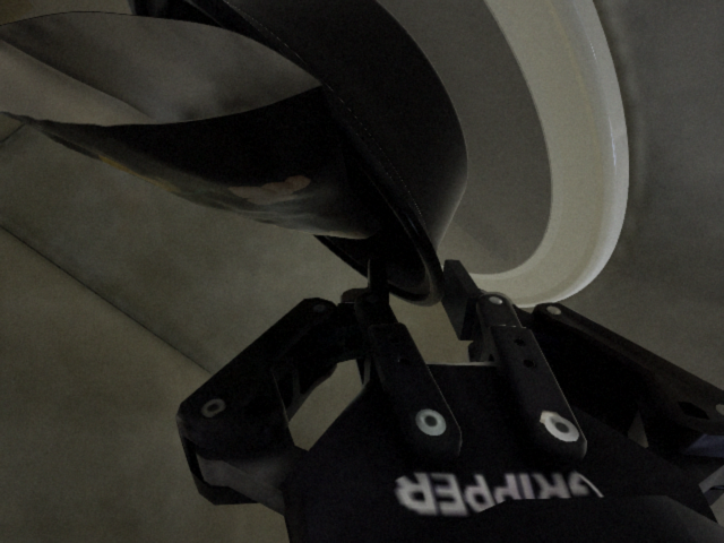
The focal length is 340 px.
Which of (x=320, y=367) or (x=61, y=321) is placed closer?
(x=320, y=367)

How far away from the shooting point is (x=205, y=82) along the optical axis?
0.108 m

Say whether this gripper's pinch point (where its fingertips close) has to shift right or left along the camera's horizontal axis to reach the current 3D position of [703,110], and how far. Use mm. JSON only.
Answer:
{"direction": "right", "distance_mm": 48}

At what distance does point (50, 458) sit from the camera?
15.3cm

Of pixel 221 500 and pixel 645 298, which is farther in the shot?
pixel 645 298

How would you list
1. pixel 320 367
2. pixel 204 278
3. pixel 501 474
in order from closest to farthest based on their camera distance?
pixel 501 474 → pixel 320 367 → pixel 204 278

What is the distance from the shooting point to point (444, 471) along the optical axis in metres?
0.065

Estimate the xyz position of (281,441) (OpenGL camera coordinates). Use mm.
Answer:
(-19, -39, -78)

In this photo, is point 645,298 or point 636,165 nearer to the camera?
point 636,165

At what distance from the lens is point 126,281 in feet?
1.047

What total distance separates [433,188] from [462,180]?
0.027 m

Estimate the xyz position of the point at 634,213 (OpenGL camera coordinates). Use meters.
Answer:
(0.083, 0.018, -0.104)

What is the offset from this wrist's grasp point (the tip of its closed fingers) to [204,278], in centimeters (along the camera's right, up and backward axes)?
(-18.4, -0.5, -17.6)

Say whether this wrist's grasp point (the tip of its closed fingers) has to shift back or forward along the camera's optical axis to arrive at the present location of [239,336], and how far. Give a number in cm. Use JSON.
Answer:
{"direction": "forward", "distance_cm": 19.7}

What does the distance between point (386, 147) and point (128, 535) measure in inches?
7.76

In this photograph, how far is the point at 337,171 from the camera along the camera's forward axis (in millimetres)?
85

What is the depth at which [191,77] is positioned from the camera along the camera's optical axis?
0.358ft

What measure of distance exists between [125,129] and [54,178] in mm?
317

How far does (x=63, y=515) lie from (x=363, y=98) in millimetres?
197

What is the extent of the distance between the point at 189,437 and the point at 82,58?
13.6 cm

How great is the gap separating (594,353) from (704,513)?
0.046 metres

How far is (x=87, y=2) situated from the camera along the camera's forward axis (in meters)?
0.228

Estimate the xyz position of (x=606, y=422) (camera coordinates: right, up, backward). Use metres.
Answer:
(0.073, -0.045, -0.102)

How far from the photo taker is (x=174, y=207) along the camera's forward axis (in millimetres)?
324

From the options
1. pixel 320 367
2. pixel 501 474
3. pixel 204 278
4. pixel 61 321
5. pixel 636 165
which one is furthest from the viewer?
pixel 204 278

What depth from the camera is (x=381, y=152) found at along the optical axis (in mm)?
102

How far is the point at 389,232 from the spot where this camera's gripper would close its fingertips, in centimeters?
6.4
